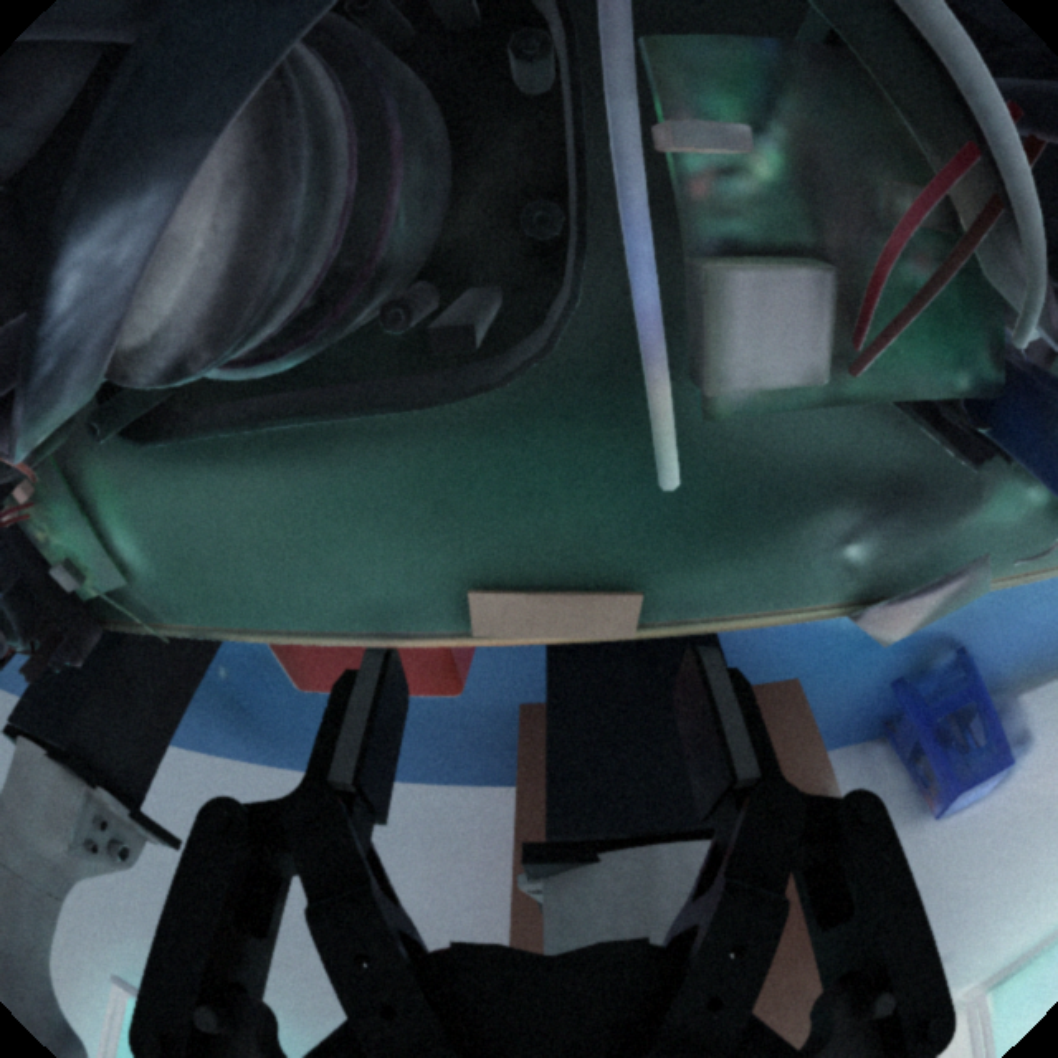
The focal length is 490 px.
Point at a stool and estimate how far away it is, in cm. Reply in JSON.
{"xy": [976, 777], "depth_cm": 95.7}
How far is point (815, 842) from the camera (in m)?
0.068
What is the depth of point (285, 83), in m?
0.030
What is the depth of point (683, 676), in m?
0.112
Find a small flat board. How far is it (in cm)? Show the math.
Location: (541, 614)
Edge pixels: (469, 614), (639, 614)
Size in the image = 639 - 469 = 170 px
Real size: about 4.6 cm
Depth = focal length * real size / size in the image = 490 * 4.6 / 170 = 13.3 cm
